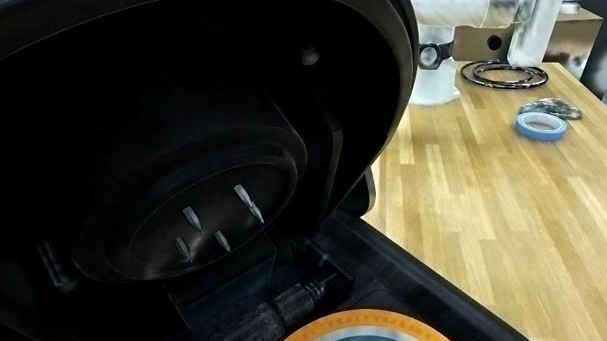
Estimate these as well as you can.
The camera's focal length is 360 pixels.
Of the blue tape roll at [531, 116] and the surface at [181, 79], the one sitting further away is the blue tape roll at [531, 116].
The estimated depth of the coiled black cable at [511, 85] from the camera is eighty-nine centimetres.
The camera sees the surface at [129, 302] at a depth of fourteen centimetres.
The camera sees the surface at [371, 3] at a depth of five centimetres.
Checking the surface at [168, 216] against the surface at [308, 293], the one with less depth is the surface at [168, 216].
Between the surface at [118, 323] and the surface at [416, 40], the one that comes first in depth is the surface at [416, 40].
